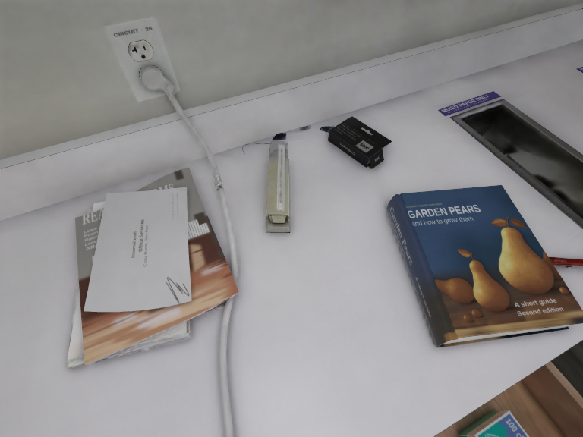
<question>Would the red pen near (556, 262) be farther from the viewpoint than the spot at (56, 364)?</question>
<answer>yes</answer>
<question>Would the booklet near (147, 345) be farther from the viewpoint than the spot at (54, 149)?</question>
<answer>no</answer>
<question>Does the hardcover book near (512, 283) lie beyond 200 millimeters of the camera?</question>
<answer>yes</answer>
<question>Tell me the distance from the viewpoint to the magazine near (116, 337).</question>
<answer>417 millimeters</answer>
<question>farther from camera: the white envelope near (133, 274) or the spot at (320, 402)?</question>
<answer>the white envelope near (133, 274)</answer>
